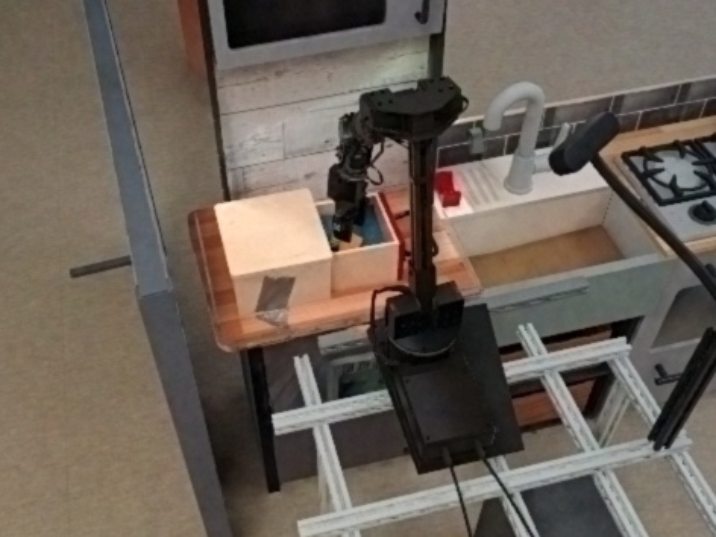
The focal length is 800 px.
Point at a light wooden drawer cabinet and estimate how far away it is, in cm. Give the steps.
Location: (270, 228)
Edge pixels: (265, 196), (290, 306)
Size in pixels = sqrt((290 - 265)**2 + (306 - 196)**2) = 113 px
True size ~ 17.6 cm
Distance = focal length * true size / size in pixels = 800 * 17.6 / 113 = 124.6 cm
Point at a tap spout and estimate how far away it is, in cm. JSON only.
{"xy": [490, 120], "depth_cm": 122.4}
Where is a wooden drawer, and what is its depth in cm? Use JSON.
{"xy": [383, 257], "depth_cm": 119.6}
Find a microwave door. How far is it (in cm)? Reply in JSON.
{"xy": [351, 9], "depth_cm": 105.9}
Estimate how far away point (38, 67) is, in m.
2.65
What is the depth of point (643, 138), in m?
1.45
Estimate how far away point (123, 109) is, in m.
1.10
